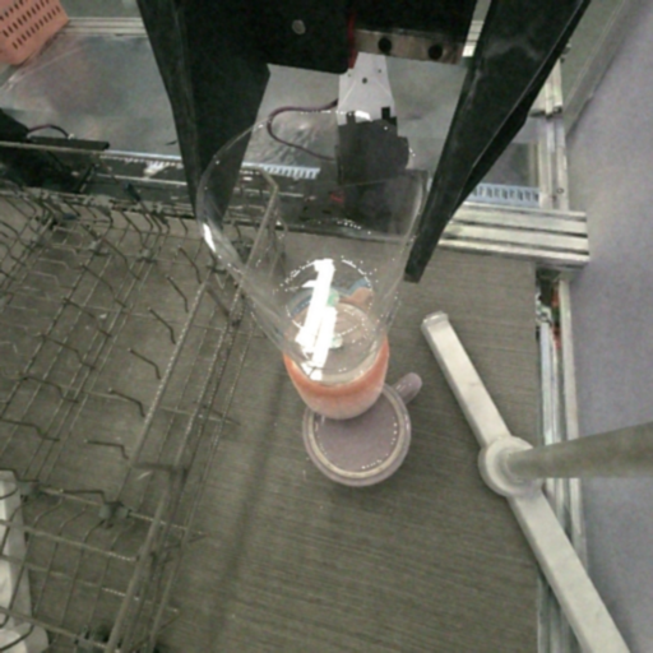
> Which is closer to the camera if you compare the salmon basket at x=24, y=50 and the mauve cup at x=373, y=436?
the mauve cup
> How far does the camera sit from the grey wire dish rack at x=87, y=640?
~30.8 cm
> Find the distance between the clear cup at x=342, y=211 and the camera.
~17.4 cm
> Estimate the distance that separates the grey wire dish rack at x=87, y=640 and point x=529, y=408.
~49.7 cm
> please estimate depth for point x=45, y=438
~37.2 cm
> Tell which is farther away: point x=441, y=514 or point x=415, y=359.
point x=415, y=359
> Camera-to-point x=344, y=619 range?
~33.1 cm
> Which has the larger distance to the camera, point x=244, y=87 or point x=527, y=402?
point x=527, y=402
